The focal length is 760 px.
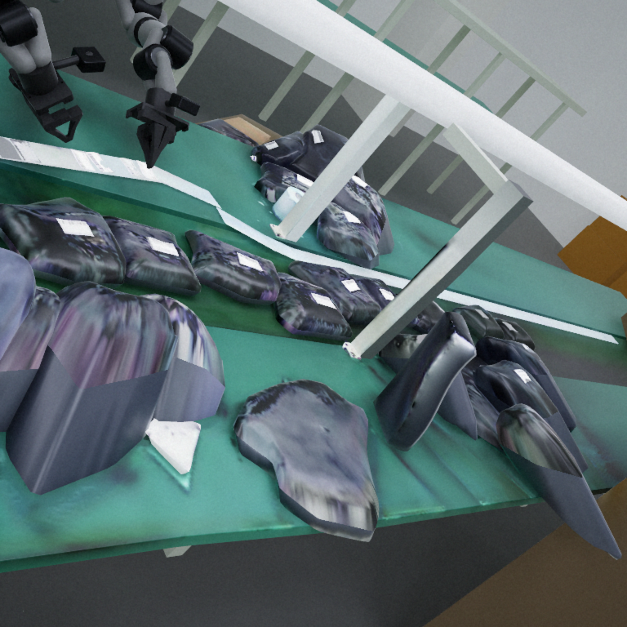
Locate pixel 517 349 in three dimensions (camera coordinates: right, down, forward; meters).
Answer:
(0.511, 0.091, 1.903)

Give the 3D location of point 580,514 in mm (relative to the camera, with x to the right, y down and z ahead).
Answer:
(580, 438, 1651)

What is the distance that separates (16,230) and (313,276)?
2.343 feet

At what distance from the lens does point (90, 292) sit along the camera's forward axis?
98.7 cm

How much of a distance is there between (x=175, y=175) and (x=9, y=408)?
0.853 metres

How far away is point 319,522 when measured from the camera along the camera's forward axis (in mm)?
1115

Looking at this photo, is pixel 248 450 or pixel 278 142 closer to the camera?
pixel 248 450

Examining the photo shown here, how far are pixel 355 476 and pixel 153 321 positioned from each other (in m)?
0.421

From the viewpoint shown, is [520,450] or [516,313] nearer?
[520,450]

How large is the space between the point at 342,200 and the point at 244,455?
1.031 m

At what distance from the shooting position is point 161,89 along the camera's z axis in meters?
1.398

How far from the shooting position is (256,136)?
7.281ft

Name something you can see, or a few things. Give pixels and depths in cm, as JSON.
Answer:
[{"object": "upright dark slab", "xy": [444, 346], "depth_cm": 134.5}, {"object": "white label backing strip", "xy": [66, 157], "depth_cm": 140.0}]

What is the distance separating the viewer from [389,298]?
6.066 ft

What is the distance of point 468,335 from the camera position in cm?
137.1

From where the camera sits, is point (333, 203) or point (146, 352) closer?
point (146, 352)

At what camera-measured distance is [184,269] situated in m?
1.340

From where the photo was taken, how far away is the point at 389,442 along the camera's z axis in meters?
1.419
